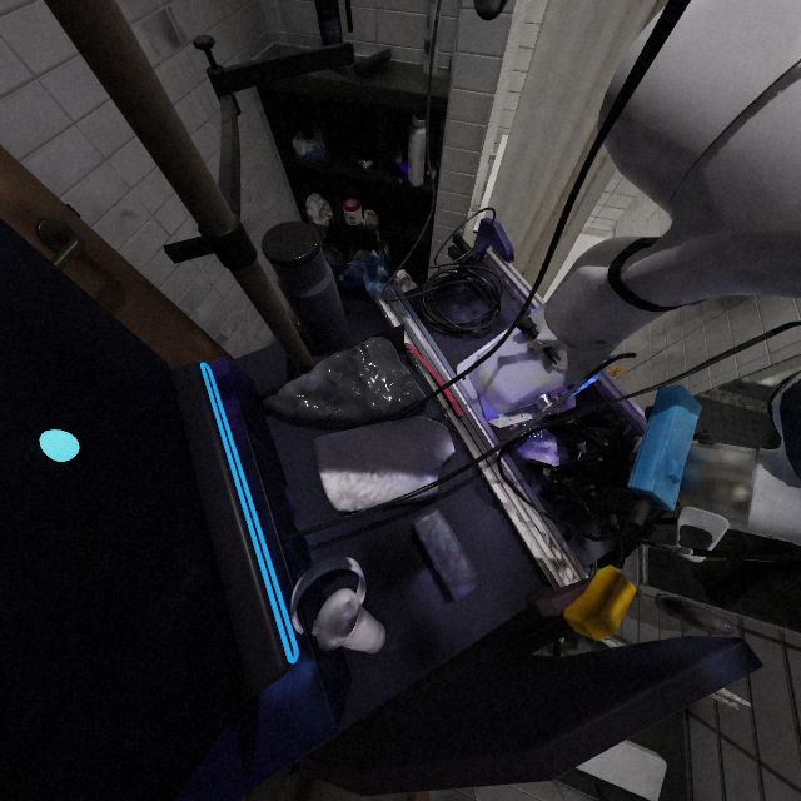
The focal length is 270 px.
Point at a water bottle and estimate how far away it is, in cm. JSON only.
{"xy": [294, 269], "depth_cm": 35.4}
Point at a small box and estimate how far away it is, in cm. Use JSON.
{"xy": [457, 581], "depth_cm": 31.4}
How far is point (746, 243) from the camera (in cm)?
18.0
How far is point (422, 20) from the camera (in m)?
0.916
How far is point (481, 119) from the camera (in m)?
0.906
